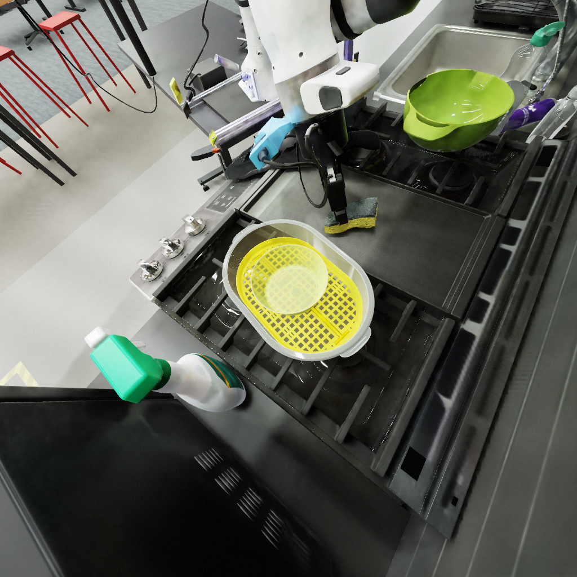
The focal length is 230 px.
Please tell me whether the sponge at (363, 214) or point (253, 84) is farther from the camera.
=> Point (253, 84).
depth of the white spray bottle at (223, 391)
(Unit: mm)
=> Approx. 347 mm.
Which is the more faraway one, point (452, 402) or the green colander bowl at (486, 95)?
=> The green colander bowl at (486, 95).
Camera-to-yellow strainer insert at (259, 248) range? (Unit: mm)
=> Approx. 438 mm.
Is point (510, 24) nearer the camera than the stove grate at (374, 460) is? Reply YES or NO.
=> NO.
